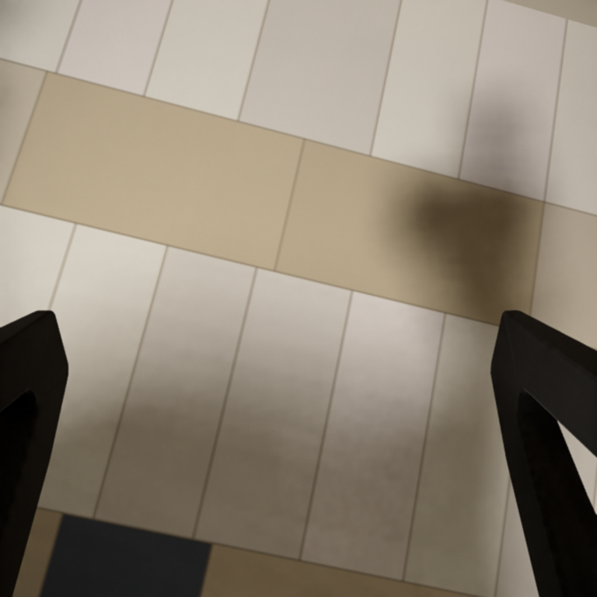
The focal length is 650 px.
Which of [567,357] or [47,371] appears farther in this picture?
[47,371]

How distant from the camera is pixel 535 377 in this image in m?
0.10

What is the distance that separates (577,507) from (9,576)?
0.09m

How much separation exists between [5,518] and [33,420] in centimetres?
1.6

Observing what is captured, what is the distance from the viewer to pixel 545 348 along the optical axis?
0.309ft

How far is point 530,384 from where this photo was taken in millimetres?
100

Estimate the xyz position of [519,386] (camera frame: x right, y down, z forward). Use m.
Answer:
(0.035, 0.014, 0.105)

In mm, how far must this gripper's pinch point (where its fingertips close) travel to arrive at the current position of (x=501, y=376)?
40

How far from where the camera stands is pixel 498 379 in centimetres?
11.6

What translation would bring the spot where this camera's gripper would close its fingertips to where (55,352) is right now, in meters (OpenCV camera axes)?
(-0.039, 0.002, -0.004)

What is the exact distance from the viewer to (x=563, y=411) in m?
0.09

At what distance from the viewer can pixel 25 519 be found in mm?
103

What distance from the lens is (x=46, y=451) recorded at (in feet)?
0.36

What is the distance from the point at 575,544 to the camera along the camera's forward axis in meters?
0.10

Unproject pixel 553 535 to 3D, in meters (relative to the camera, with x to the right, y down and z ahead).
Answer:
(0.037, 0.035, 0.095)

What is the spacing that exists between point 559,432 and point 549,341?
19 millimetres

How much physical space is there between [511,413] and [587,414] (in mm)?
27

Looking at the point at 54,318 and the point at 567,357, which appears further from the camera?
the point at 54,318

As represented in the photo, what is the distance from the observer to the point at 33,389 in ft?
0.34

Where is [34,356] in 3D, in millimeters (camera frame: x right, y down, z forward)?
(-42, 9, 105)

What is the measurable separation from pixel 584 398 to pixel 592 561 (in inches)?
1.08

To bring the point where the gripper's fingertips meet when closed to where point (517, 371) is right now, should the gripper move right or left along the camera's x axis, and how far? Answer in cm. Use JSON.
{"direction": "right", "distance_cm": 3.9}
